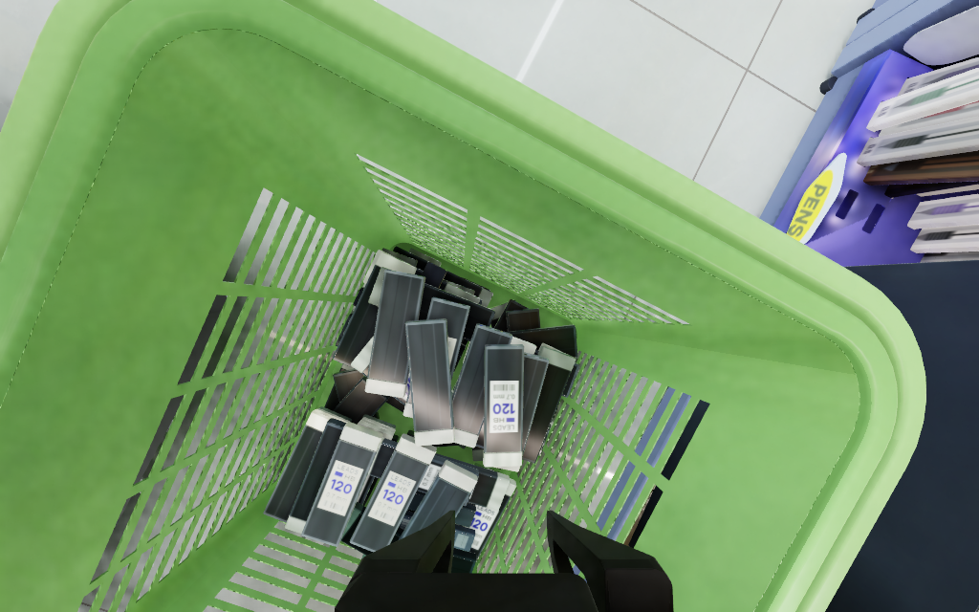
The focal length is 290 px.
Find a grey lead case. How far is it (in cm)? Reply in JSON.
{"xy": [386, 359], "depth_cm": 23.1}
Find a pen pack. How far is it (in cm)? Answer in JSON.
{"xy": [970, 240], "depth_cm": 22.7}
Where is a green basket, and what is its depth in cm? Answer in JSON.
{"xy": [204, 123], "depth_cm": 10.1}
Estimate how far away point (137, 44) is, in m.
0.078
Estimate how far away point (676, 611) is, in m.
0.130
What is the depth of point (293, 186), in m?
0.148
